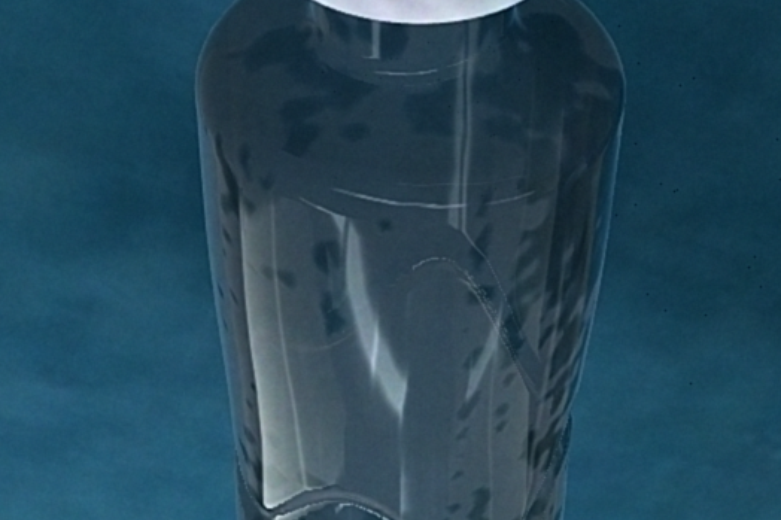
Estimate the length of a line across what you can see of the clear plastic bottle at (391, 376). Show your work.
Actual size: about 4.6 cm
Endpoints: (226, 376), (581, 376)
Size in the image = 581 - 226 = 355 px
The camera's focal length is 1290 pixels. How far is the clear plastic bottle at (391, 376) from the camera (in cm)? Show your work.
Distance = focal length * actual size / size in the image = 1290 * 4.6 / 355 = 16.7 cm
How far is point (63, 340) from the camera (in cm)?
23.0
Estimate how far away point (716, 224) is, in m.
0.205
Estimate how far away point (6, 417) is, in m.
0.246
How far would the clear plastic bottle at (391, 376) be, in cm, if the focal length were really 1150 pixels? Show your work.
Distance = focal length * actual size / size in the image = 1150 * 4.6 / 355 = 14.9 cm
